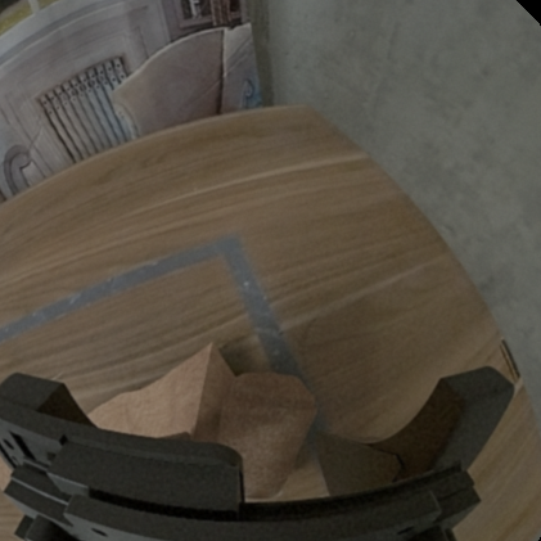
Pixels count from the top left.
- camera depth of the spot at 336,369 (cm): 19.1
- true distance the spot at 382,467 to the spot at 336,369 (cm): 13.0
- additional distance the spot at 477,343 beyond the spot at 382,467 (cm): 14.3
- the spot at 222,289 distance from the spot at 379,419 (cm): 16.4
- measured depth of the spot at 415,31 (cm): 17.7
